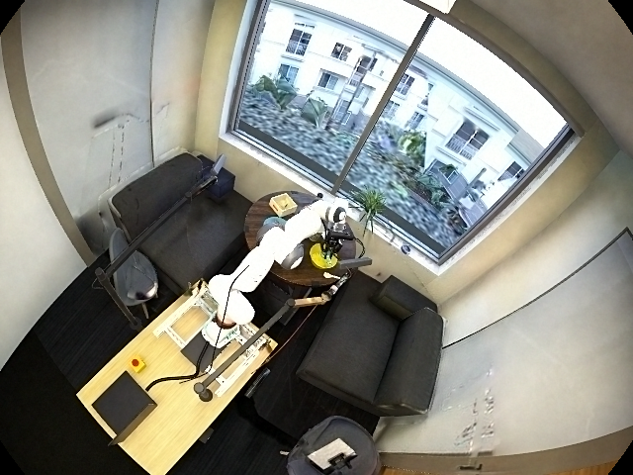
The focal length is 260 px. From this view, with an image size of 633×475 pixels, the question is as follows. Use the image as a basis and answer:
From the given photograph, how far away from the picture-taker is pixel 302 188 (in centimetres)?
230.8

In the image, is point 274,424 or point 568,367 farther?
point 274,424

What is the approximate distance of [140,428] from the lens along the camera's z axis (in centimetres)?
81.3

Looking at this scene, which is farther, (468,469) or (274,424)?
(274,424)

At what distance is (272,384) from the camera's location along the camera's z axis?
6.371 feet

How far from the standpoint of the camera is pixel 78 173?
51.82 inches

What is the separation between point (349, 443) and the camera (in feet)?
4.67

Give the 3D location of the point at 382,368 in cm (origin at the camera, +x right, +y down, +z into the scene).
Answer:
(56.2, 111.9, 197.0)

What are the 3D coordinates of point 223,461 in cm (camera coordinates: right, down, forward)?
(-73.0, 174.9, 139.2)

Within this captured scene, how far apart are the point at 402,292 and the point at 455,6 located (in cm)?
232.9

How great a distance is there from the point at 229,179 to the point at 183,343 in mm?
1691

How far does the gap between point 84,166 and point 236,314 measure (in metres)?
1.69

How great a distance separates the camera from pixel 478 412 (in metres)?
1.11

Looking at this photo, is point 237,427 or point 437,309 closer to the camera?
point 237,427

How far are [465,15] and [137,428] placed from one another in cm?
281.5

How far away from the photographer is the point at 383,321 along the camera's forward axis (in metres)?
2.27

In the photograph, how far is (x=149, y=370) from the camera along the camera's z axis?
1.02 metres
